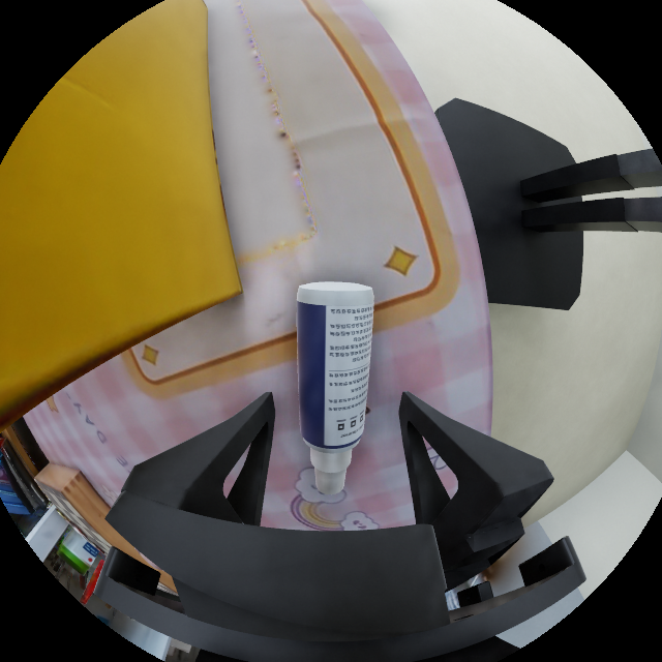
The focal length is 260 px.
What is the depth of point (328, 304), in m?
0.089
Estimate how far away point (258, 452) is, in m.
0.097
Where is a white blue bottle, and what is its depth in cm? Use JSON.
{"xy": [341, 320], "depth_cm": 9.1}
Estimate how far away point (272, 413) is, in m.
0.114
